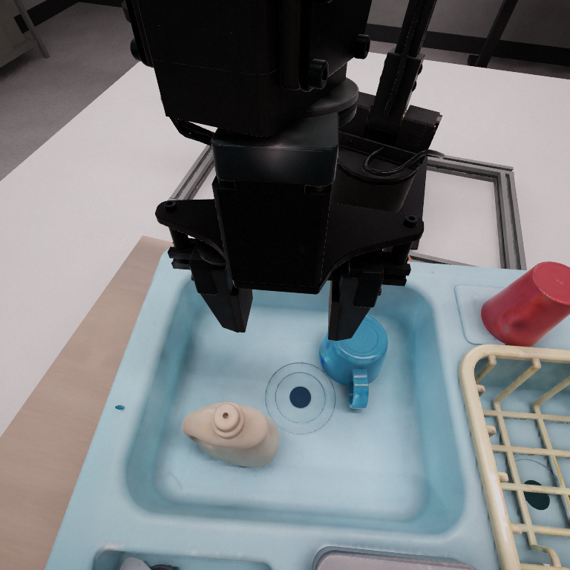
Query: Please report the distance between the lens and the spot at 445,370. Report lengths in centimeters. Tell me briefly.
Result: Roughly 23.0 cm from the viewpoint.
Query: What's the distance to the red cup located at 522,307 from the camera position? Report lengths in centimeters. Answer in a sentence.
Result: Its depth is about 21.4 cm.
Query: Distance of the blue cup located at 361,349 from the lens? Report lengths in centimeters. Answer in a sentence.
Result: The blue cup located at 361,349 sits about 25.6 cm away.
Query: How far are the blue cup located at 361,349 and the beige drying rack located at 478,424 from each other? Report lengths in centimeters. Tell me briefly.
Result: Around 8.7 cm.
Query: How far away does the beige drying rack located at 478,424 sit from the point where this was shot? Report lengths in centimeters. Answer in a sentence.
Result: The beige drying rack located at 478,424 sits about 20.2 cm away.
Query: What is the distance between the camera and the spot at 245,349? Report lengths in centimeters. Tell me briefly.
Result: 29.9 cm, roughly.
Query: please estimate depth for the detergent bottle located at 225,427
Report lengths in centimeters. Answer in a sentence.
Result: I'd estimate 17.5 cm.
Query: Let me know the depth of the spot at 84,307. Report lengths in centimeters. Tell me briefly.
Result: Estimated at 38.6 cm.
